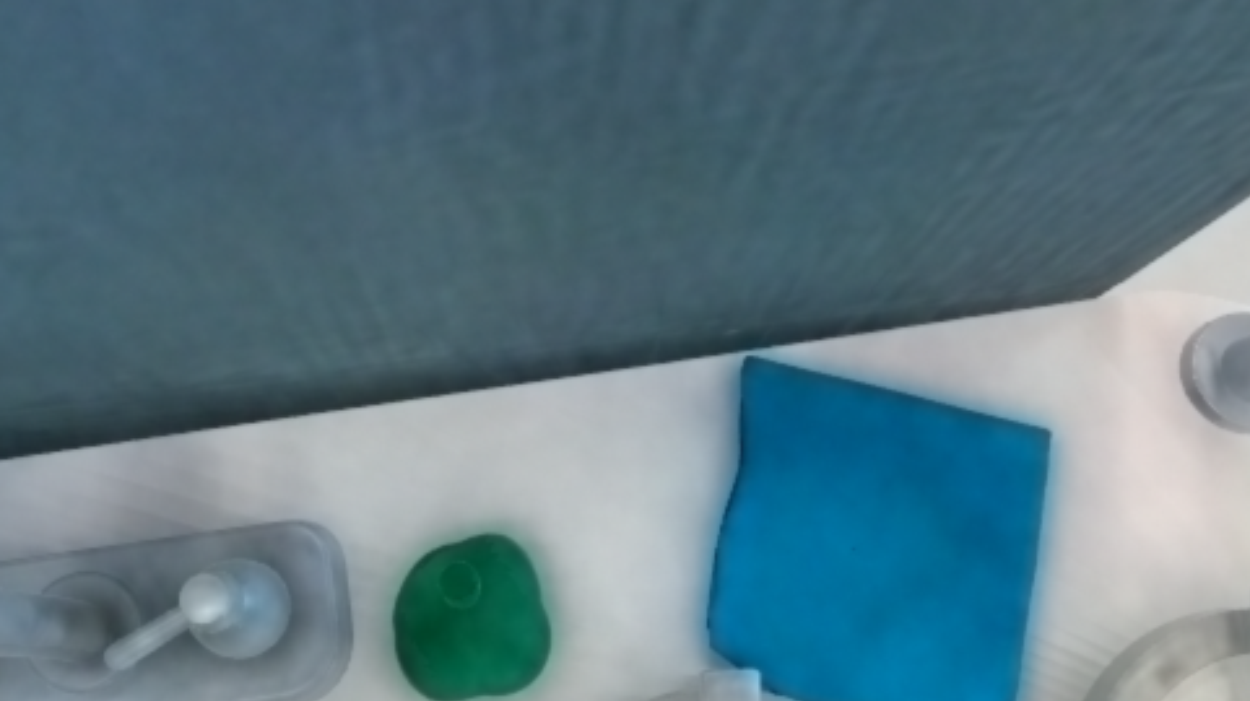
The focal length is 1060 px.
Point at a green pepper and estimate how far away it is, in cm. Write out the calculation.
Pixel: (450, 624)
Opposite edges: (392, 628), (545, 607)
Size in pixels = sqrt((545 - 392)**2 + (628 - 607)**2) = 154 px
Real size ~ 4.7 cm
Depth = focal length * real size / size in pixels = 1060 * 4.7 / 154 = 32.4 cm
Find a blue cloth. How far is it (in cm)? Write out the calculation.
Pixel: (923, 632)
Opposite edges: (722, 518), (1031, 593)
Size in pixels = sqrt((1031 - 722)**2 + (593 - 518)**2) = 318 px
Real size ~ 9.9 cm
Depth = focal length * real size / size in pixels = 1060 * 9.9 / 318 = 33.0 cm
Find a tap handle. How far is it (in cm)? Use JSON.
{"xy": [253, 598], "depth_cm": 30.4}
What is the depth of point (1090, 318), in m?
0.36
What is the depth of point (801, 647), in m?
0.33
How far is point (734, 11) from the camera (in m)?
0.18
